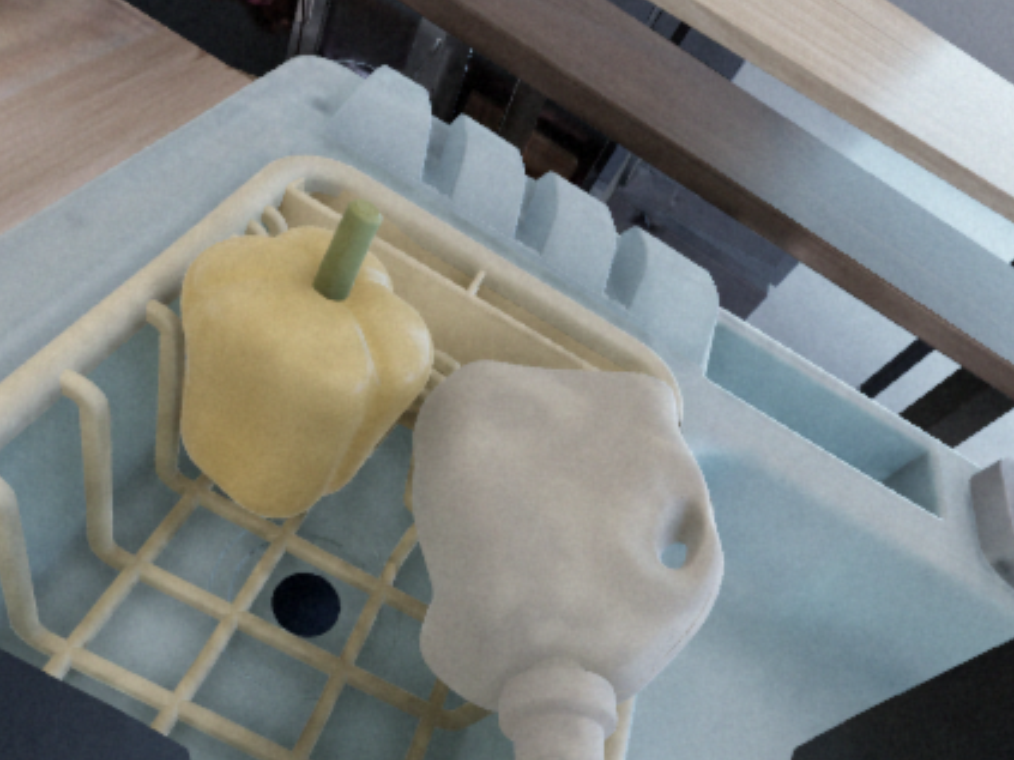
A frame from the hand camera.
> I'm curious how wide the yellow bell pepper is.
A: 5.5 cm
B: 11.5 cm
A
> Which object has the greater depth, the white bottle or the yellow dish rack at [490, 322]?
A: the white bottle
B: the yellow dish rack
B
> How much distance separates the camera from the yellow bell pepper?
A: 9.1 cm
B: 21.9 cm
C: 5.9 cm
D: 14.2 cm
D
